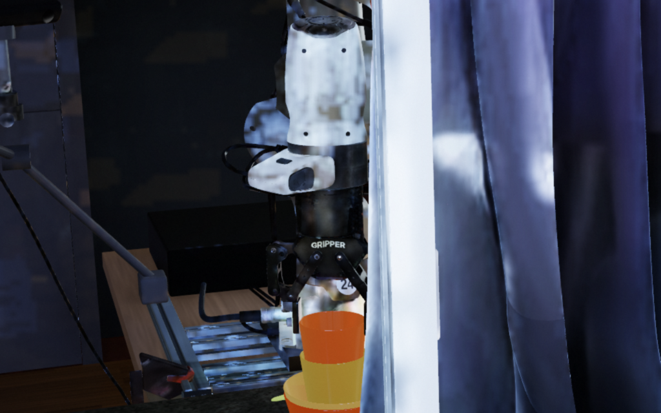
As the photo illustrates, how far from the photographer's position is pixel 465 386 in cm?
119.0

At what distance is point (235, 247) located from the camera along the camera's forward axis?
2449 millimetres

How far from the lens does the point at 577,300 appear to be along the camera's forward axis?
1124 mm

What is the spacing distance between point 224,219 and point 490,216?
158.8cm

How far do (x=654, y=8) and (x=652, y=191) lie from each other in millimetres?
160

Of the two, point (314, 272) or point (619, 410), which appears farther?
point (314, 272)

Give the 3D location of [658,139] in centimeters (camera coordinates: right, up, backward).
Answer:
(28.3, 5.8, -111.3)

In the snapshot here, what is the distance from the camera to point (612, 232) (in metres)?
1.093

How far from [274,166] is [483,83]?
1.267 feet

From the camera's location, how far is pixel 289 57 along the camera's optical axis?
1.379 meters

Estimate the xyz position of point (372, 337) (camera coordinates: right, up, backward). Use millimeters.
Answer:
(37, -114, -1128)

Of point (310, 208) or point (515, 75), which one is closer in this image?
point (515, 75)

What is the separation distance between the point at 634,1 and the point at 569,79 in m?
0.082

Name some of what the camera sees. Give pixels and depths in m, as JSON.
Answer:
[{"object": "yellow bowl", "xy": [290, 389], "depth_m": 1.498}]

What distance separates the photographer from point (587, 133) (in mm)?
1081

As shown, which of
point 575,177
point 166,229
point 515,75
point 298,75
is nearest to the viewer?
point 515,75

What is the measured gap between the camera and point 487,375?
46.70 inches

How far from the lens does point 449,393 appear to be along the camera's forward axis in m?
1.191
